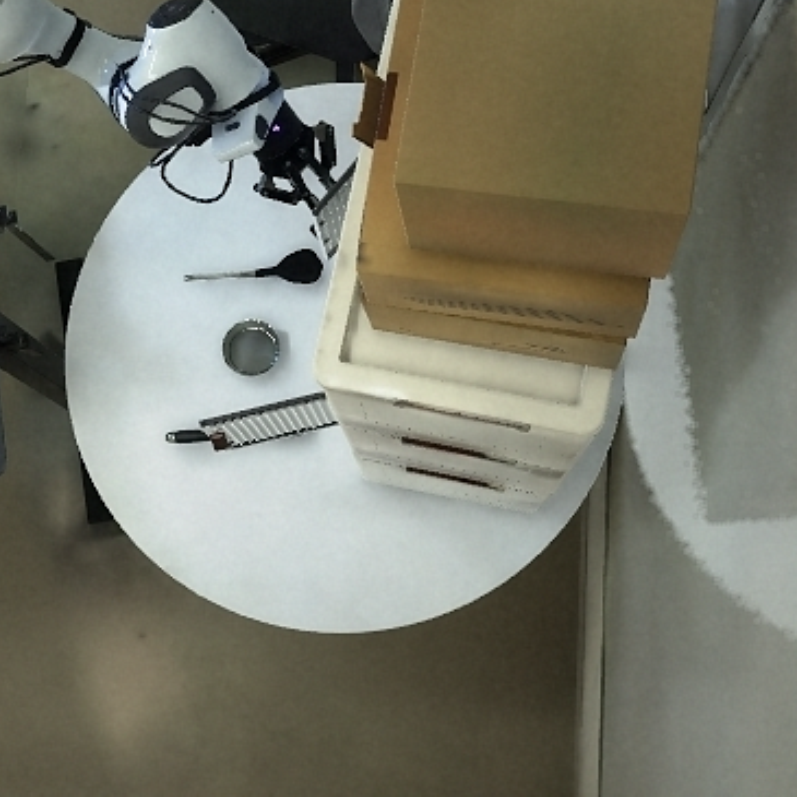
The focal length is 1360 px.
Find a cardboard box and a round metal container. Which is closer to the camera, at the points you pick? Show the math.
Cardboard box: at (562, 343), depth ≈ 125.9 cm
Round metal container: at (263, 350), depth ≈ 222.2 cm
Depths: 125.9 < 222.2
Answer: cardboard box
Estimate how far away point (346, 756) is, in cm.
278.5
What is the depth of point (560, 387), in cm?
133.8
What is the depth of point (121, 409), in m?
2.239
